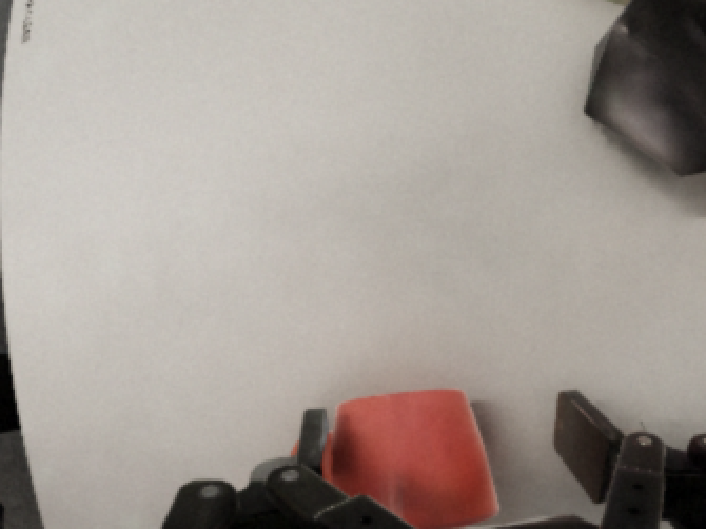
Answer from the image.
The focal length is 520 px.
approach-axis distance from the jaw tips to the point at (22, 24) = 4.4 inches
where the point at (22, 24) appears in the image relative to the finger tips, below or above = above
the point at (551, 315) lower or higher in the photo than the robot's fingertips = higher
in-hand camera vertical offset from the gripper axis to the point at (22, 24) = up: 7.4 inches
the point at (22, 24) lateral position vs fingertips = left: 8.7 inches
